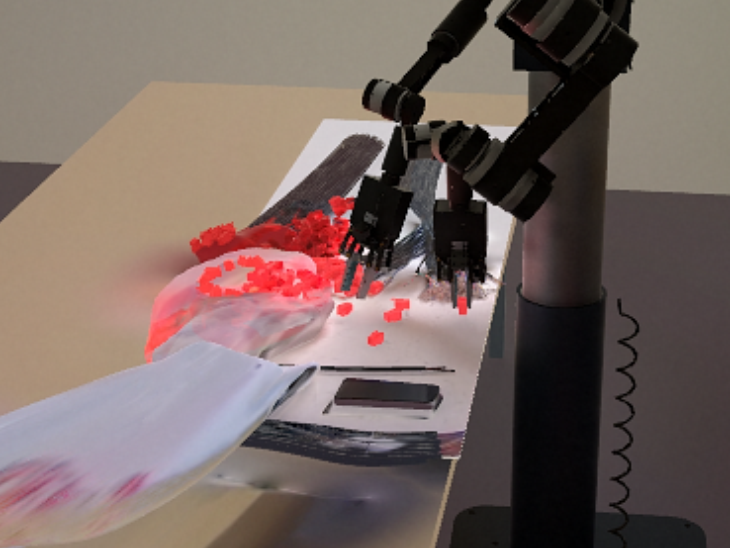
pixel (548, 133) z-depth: 7.8 feet.
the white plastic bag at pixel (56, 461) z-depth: 7.9 feet.
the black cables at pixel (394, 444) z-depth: 8.3 feet.
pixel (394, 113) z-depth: 9.8 feet.
